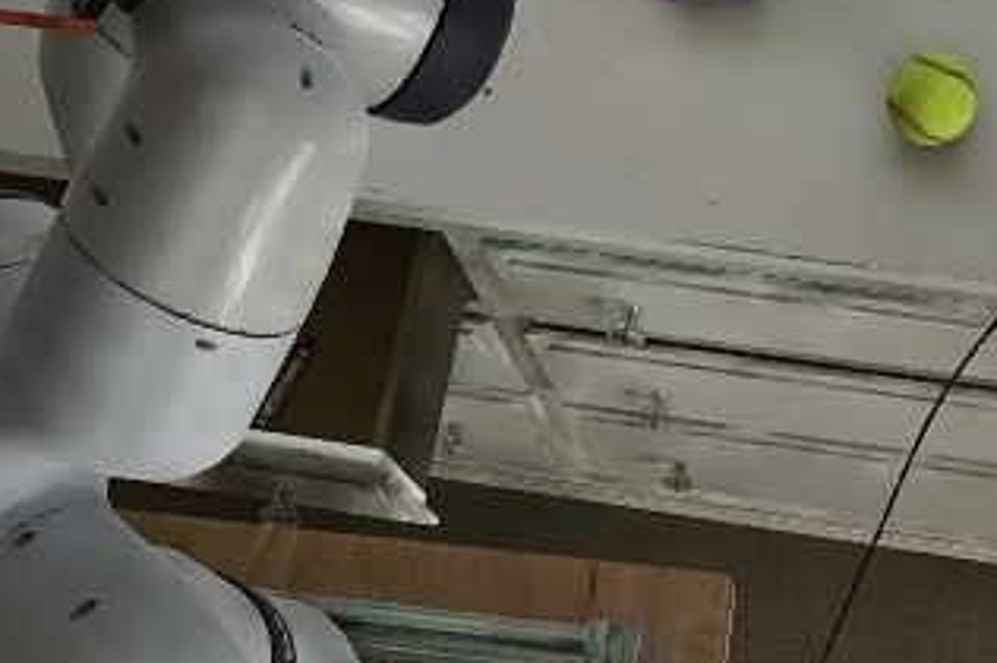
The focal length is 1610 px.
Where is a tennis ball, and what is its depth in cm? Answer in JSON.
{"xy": [948, 99], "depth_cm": 109.0}
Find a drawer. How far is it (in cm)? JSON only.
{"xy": [560, 292], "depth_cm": 131.8}
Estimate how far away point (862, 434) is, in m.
1.53
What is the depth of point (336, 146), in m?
0.65
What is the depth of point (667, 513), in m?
2.00
